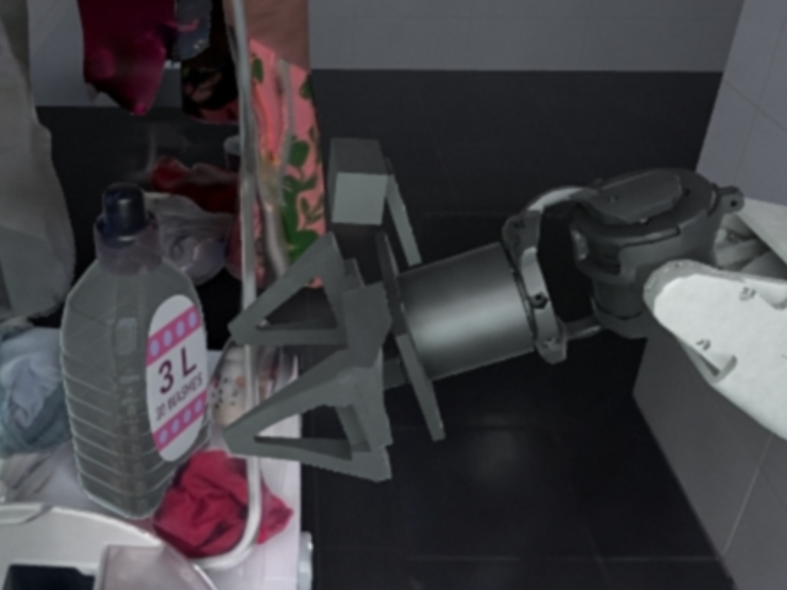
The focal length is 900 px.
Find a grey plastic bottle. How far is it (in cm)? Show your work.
Pixel: (131, 364)
Edges: (60, 355), (206, 344)
Size in pixels = sqrt((206 - 60)**2 + (355 - 344)**2) = 146 px
Physical size ~ 13.8 cm
Depth = focal length * physical size / size in pixels = 900 * 13.8 / 146 = 85.1 cm
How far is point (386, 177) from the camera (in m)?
0.392
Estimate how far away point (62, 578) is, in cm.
74.7
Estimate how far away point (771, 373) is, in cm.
41.9
